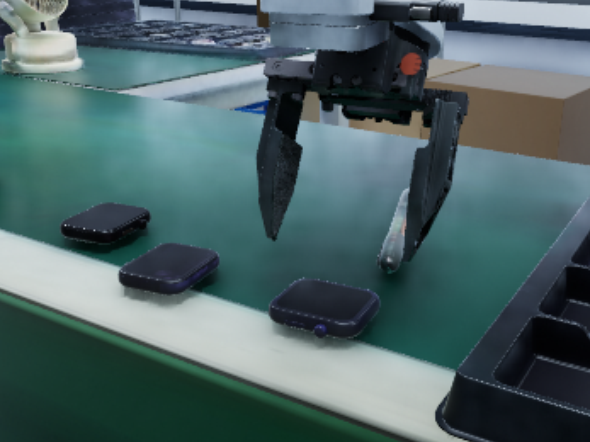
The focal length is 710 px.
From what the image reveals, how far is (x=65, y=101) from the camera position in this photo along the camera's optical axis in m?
0.825

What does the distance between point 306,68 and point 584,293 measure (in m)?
0.177

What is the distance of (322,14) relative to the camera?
278mm

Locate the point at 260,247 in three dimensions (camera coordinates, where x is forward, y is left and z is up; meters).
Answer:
(0.427, 0.020, -0.016)

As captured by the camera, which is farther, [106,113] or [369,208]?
[106,113]

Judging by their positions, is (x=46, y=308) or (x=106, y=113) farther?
(x=106, y=113)

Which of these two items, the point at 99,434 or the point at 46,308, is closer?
the point at 99,434

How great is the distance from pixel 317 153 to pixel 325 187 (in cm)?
9.4

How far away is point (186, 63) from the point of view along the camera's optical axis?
1077mm

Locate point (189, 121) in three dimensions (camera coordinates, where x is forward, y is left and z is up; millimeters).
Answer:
(733, 106, 101)

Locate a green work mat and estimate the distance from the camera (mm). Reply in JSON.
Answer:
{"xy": [101, 67], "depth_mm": 1037}

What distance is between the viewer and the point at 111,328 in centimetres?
34.0

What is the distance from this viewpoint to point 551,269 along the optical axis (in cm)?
33.9

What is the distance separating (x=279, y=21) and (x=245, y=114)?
47.7cm

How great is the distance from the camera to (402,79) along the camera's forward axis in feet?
1.078

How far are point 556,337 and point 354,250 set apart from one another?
15.0 centimetres

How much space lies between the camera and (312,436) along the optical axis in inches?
10.49

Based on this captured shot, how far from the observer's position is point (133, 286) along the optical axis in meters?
0.365
